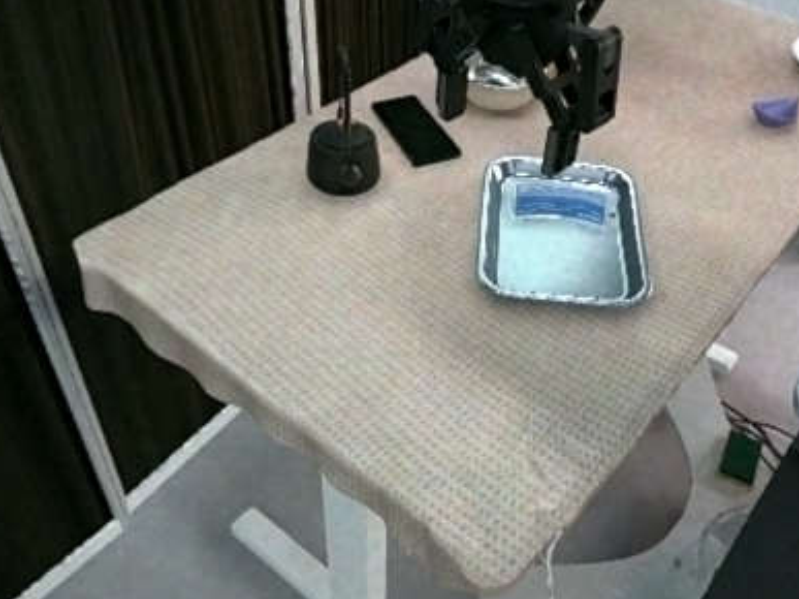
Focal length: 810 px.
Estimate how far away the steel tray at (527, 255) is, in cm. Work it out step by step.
Physical size ≈ 19.2 cm
Edge pixels: (479, 223), (643, 238)
Size in pixels = √((643 − 479)² + (238 − 223)²) = 165 px
Distance = focal length × physical size ÷ size in pixels = 810 × 19.2 ÷ 165 = 94.3 cm
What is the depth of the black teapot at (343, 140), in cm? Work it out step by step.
Physical size ≈ 17.8 cm
Edge pixels: (343, 47), (343, 195)
Size in pixels = 195 − 47 = 148 px
Distance = focal length × physical size ÷ size in pixels = 810 × 17.8 ÷ 148 = 97.4 cm
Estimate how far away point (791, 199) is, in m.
1.049
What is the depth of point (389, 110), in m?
1.132
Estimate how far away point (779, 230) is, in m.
0.998
